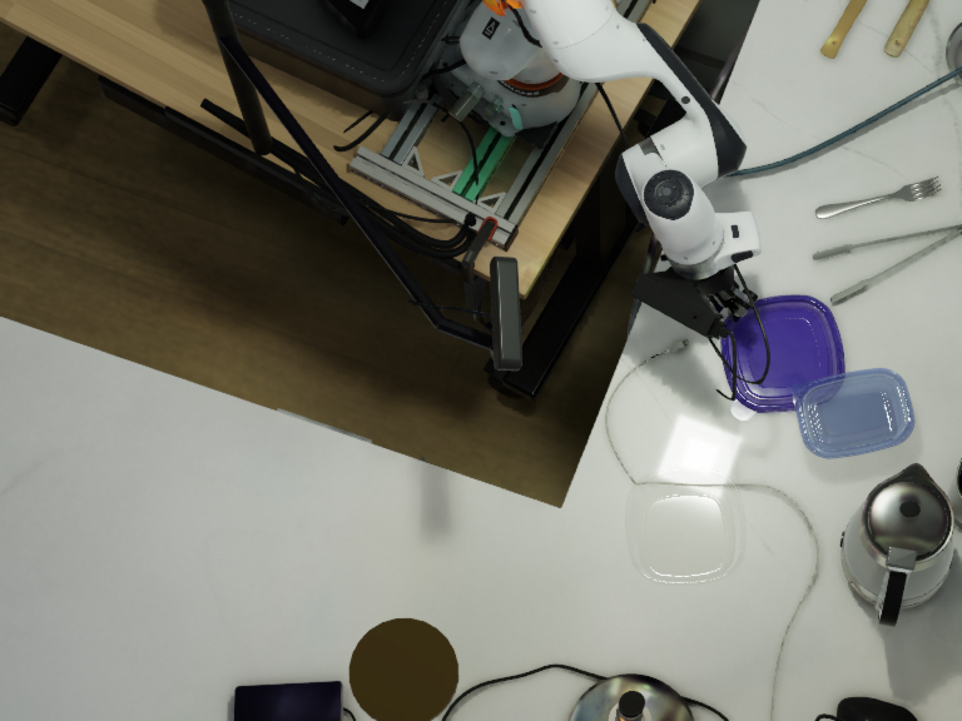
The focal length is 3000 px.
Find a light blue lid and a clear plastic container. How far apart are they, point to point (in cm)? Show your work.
Light blue lid: at (848, 416), depth ≈ 426.8 cm
Clear plastic container: at (672, 527), depth ≈ 430.8 cm
Offset across the image ≈ 29.6 cm
Depth offset = 430.8 - 426.8 = 4.0 cm
Straight-line distance = √(offset across the image² + depth offset²) = √(29.6² + 4.0²) = 29.9 cm
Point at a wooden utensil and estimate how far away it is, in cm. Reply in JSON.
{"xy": [899, 30], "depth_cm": 449.3}
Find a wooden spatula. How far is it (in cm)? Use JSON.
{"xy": [827, 49], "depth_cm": 449.0}
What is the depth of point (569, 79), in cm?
459.7
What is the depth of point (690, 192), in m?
4.042
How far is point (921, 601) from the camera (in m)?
4.246
